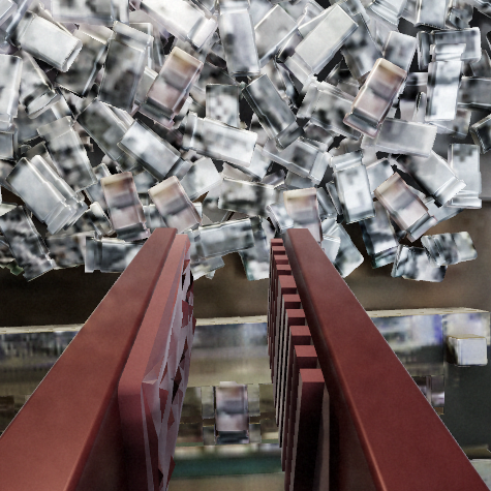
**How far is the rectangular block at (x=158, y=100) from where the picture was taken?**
about 4.0 inches

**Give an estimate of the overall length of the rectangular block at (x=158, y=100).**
about 0.7 inches

